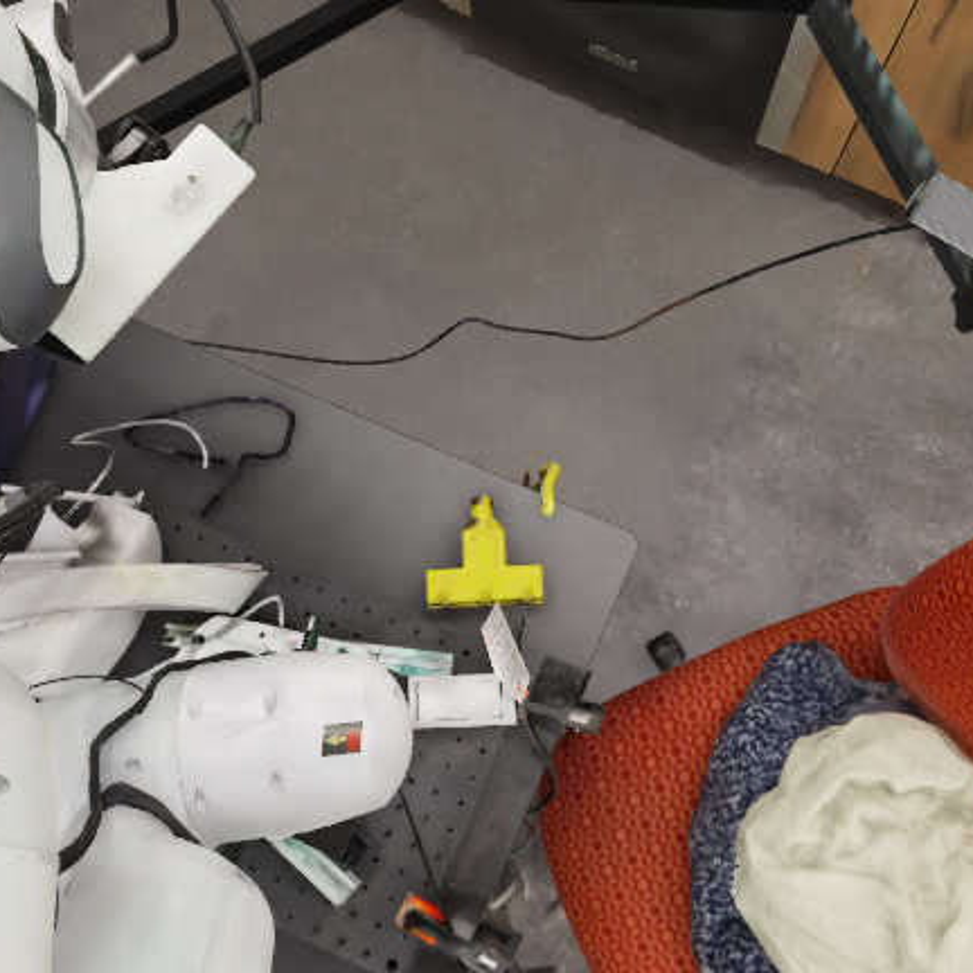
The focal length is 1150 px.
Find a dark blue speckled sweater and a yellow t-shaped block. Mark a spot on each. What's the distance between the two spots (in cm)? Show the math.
Dark blue speckled sweater: at (800, 683), depth ~ 126.2 cm
Yellow t-shaped block: at (501, 582), depth ~ 107.1 cm
Offset across the image ~ 34.7 cm
Depth offset = 126.2 - 107.1 = 19.1 cm
Straight-line distance = sqrt(offset across the image**2 + depth offset**2) = sqrt(34.7**2 + 19.1**2) = 39.6 cm
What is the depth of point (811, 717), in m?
1.242
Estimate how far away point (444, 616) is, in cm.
110.2
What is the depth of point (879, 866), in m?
1.099
